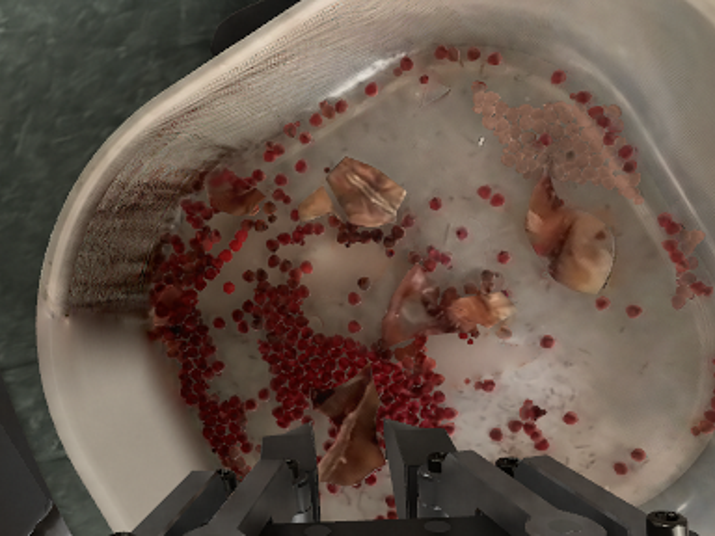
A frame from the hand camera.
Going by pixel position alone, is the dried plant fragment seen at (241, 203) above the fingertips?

Yes.

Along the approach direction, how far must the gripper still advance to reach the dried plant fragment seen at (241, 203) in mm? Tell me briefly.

Approx. 61 mm.

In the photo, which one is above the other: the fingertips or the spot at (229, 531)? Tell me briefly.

The fingertips appear above the spot at (229, 531) in the photo.

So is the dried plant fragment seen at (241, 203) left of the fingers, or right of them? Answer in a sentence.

I'm going with left.

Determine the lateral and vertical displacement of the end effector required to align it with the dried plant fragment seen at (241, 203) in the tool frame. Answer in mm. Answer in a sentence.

It's 34 mm to the left and 61 mm up.

